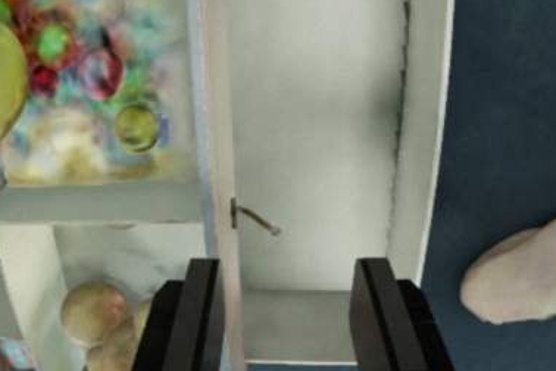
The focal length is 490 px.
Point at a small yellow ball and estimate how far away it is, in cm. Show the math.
Position in the image: (133, 137)
Edges: (136, 104), (136, 154)
Span in the image = 154 - 104 = 50 px
Physical span: about 1.6 cm
Distance = focal length * physical span / span in the image = 490 * 1.6 / 50 = 15.7 cm
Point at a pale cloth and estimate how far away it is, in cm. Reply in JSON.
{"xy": [552, 262], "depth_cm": 40.3}
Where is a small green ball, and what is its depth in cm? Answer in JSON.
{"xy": [49, 50], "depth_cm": 14.2}
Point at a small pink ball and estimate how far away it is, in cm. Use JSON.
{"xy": [102, 78], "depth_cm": 14.6}
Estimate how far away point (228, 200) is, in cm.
17.8
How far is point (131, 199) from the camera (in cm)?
16.3
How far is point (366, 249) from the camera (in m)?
0.278
